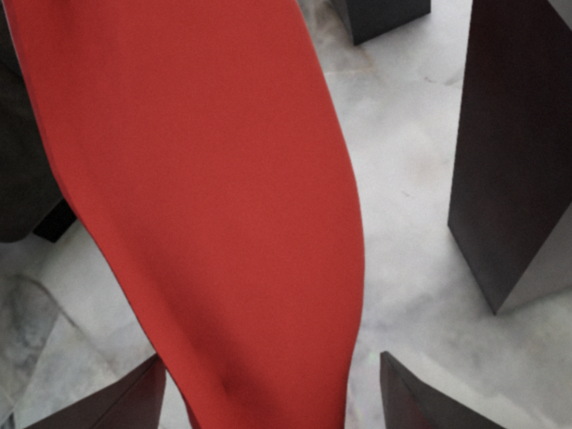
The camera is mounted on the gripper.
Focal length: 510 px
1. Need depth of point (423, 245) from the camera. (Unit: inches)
It's about 28.6 in away.
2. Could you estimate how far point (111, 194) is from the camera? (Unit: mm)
About 134 mm.
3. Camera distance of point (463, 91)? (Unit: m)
0.426 m.
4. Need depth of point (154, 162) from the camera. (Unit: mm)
Around 133 mm.
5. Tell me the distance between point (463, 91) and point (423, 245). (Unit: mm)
I'd say 338 mm.
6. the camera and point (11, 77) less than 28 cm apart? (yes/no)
no
